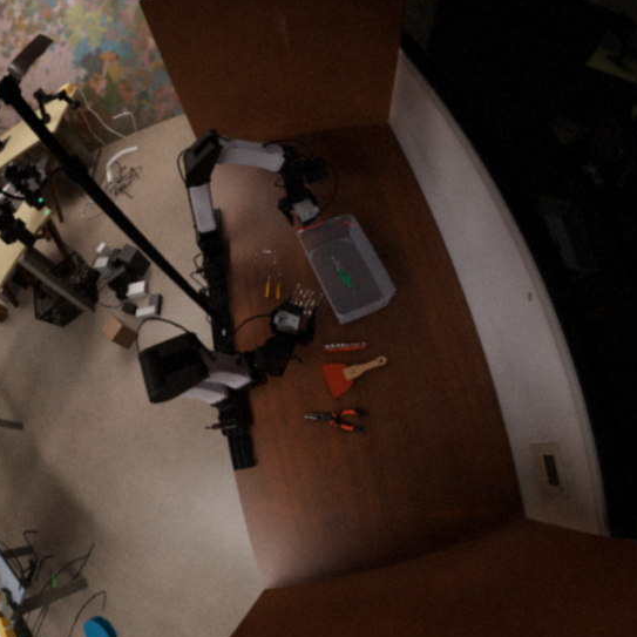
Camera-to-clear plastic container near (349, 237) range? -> Around 1.149 metres.
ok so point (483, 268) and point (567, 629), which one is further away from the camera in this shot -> Point (483, 268).
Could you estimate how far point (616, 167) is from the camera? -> Around 0.396 metres.
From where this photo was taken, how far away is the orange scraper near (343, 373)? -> Around 0.973 metres.
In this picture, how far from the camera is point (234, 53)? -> Around 0.942 metres.
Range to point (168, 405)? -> Around 1.739 metres.
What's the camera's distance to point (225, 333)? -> Around 1.038 metres.
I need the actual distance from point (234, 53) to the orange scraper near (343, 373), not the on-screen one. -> Around 1.127 metres.
